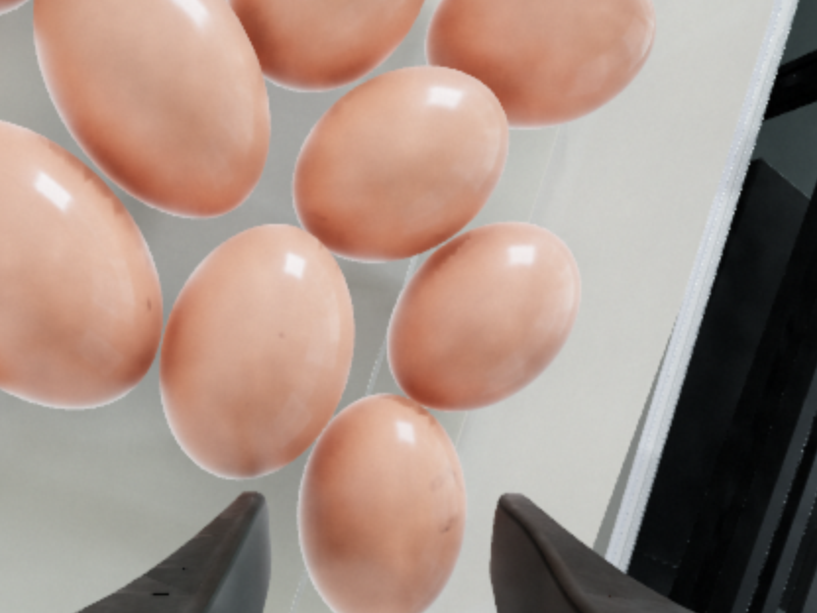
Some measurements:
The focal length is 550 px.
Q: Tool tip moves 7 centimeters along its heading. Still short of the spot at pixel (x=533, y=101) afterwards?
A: no
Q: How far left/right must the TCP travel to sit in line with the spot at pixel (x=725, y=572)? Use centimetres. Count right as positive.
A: 16.2
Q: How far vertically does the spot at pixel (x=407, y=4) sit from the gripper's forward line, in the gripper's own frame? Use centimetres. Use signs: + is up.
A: 11.0
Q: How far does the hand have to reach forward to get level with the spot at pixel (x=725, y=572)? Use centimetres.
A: 11.4
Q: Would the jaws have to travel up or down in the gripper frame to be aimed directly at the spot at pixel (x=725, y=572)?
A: down
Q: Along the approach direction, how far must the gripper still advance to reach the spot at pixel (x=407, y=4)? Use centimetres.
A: 3.9
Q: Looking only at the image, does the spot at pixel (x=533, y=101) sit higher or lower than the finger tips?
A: higher
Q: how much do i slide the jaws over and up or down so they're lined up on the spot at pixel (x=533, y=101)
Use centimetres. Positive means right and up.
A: (3.8, 9.3)
